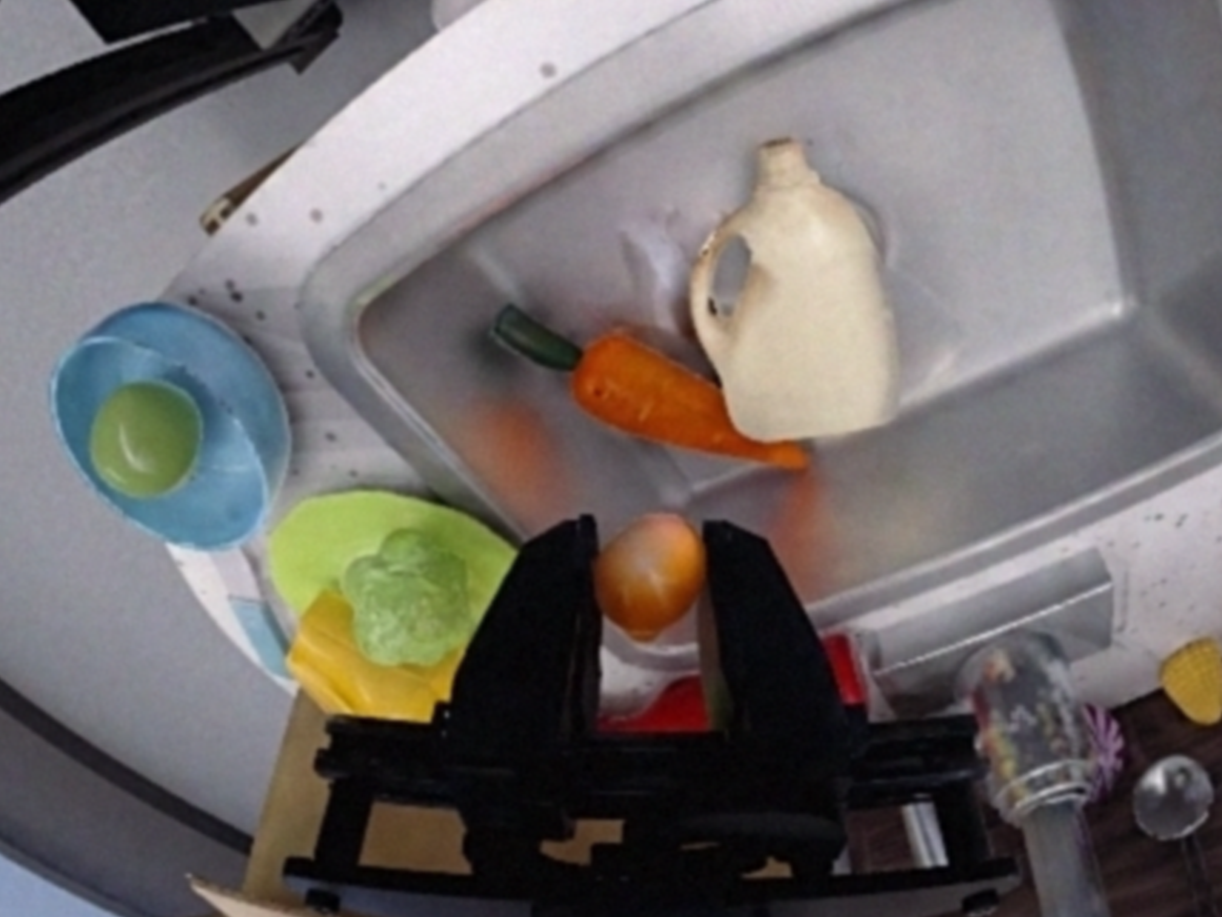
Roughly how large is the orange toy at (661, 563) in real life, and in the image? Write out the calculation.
Real span ≈ 2.0 cm
Edge pixels: (608, 617), (696, 528)
Span in the image = √((696 - 608)² + (617 - 528)²) = 125 px
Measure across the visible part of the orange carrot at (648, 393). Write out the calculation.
Real span ≈ 2.8 cm
Edge pixels: (629, 433), (667, 357)
Span in the image = √((667 - 629)² + (433 - 357)²) = 85 px
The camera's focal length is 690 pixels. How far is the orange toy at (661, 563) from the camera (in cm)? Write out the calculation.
Depth = focal length · real span / span in the image = 690 · 2.0 / 125 = 11.0 cm
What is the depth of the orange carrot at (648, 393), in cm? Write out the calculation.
Depth = focal length · real span / span in the image = 690 · 2.8 / 85 = 22.7 cm
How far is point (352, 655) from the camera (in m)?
0.19
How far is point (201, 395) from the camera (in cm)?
16.6
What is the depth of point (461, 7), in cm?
21.3
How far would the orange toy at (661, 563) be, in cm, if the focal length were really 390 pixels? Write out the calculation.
Depth = focal length · real span / span in the image = 390 · 2.0 / 125 = 6.2 cm
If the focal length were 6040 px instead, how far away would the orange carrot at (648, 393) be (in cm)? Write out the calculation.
Depth = focal length · real span / span in the image = 6040 · 2.8 / 85 = 199.0 cm
